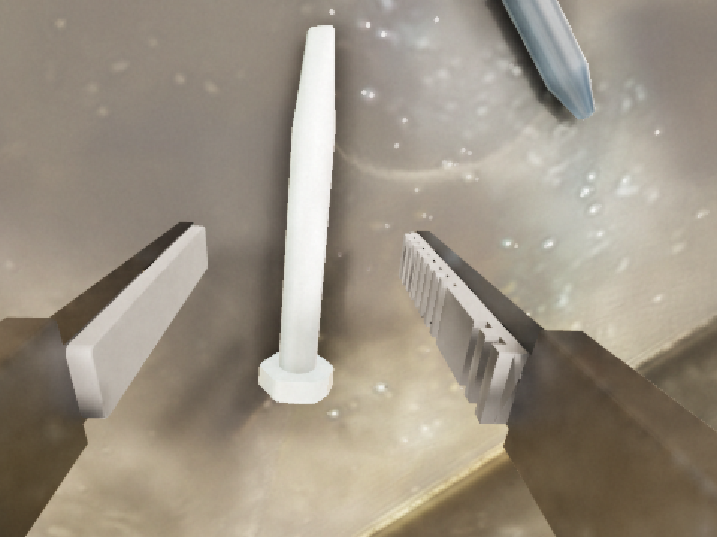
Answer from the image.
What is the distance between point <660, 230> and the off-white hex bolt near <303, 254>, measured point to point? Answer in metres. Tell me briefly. Measured in 3D, the distance from point <660, 230> to the off-white hex bolt near <303, 254> is 0.174 metres.
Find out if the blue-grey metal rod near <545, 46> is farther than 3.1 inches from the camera yes
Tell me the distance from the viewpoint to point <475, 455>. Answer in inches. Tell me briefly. Along the camera's viewing axis, point <475, 455> is 8.8 inches out.
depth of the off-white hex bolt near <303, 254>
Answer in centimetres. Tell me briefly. In this image, the depth of the off-white hex bolt near <303, 254> is roughly 15.5 centimetres.
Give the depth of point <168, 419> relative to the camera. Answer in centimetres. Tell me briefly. Measured from the camera, point <168, 419> is 19.1 centimetres away.
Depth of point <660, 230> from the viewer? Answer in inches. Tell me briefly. The camera is separated from point <660, 230> by 7.7 inches.
